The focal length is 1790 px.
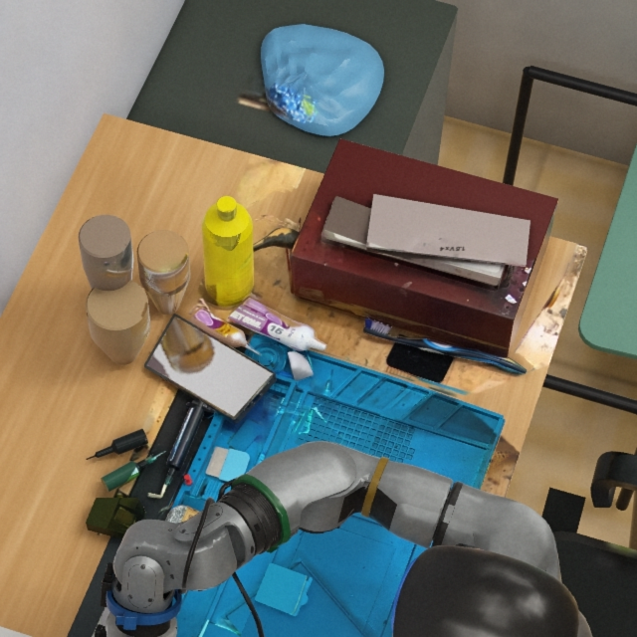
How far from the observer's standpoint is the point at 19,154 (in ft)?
6.475

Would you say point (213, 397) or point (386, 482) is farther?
point (213, 397)

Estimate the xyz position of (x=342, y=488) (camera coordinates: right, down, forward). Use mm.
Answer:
(22, 151, 1594)

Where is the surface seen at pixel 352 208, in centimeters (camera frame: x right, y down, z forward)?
(3.9, -12.5, 203.5)

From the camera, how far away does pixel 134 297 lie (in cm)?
195.8

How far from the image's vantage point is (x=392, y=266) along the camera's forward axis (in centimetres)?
200.8

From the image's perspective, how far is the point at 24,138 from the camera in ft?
6.479

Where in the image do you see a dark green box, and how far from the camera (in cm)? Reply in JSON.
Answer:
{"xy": [113, 520], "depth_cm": 191.7}

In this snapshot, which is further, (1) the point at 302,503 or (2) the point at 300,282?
(2) the point at 300,282

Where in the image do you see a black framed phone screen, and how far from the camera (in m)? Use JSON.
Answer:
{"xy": [215, 362], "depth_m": 2.024}

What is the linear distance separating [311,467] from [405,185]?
22.22 inches

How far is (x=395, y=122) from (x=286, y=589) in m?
0.715

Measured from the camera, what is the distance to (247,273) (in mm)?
2048

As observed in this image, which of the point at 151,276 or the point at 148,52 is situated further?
the point at 148,52

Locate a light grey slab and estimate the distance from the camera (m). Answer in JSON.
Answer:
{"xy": [459, 232], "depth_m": 2.016}

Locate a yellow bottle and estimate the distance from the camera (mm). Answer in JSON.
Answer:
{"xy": [218, 245], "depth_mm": 1984}

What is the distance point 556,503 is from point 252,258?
0.617 meters

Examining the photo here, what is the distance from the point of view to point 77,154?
217.4 centimetres

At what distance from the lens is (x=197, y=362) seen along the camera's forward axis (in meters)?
2.026

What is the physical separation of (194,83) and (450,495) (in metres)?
0.941

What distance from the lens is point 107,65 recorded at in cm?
219.1

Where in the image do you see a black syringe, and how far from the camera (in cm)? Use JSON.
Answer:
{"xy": [175, 458], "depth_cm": 195.5}
